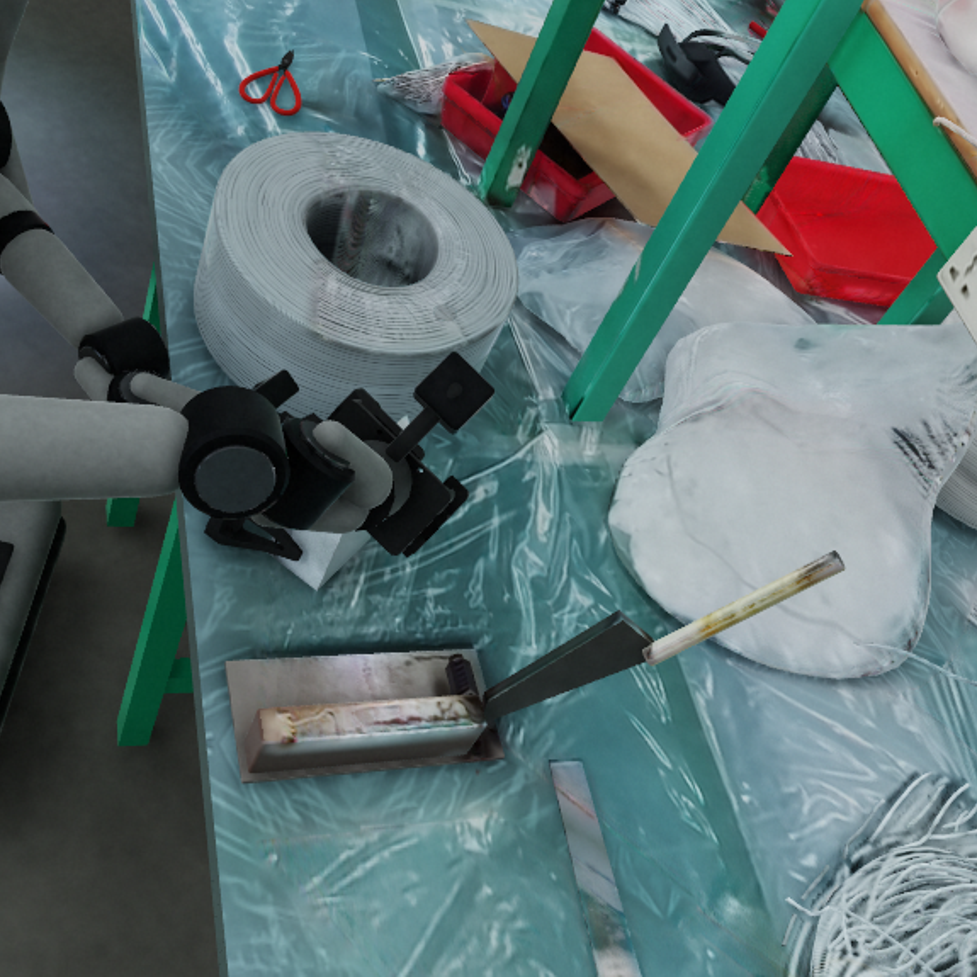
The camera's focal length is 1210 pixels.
Question: Edge to edge, how wide is the large light-grey coil at (481,276)? [centimeters] Leave out the unit.
Answer: 30.4

Question: What's the camera depth reading for the lever cutter? [centimeters] Leave out the unit.
Answer: 92.1

Question: Figure out whether the large light-grey coil at (481,276) or the ruler is nearer the camera.
Answer: ruler

Question: What's the as-the-crow-flies distance from the ruler at (583,838) to the large light-grey coil at (481,276)? [centimeters] Leave out the unit.
Answer: 55.4

